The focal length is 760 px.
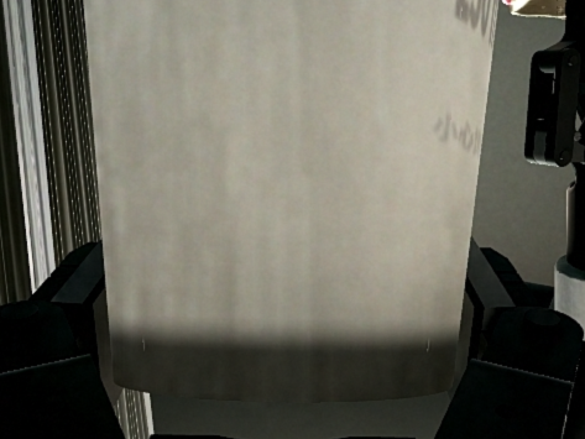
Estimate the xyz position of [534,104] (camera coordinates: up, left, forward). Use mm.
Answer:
(61, -128, 401)

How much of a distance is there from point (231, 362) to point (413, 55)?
0.05 metres

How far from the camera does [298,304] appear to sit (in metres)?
0.10

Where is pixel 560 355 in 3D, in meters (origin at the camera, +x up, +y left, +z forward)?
(-0.018, -0.036, 0.102)

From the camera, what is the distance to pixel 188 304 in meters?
0.10

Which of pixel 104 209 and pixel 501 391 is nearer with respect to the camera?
pixel 501 391

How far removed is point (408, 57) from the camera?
0.324ft

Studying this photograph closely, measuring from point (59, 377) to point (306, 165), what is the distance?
0.126 ft

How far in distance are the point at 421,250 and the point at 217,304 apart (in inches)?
1.10

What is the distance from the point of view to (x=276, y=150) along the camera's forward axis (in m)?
0.10

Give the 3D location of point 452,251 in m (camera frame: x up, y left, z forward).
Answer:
(-0.005, -0.022, 0.107)

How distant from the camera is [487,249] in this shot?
0.15 metres

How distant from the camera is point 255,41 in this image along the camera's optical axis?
95mm

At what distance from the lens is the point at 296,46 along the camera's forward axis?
9.5 centimetres

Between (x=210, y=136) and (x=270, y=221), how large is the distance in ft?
0.04

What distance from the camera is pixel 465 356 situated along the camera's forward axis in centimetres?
12.1

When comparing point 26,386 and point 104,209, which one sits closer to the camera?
point 26,386

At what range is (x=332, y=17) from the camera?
0.10m

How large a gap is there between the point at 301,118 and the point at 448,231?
2.7 cm
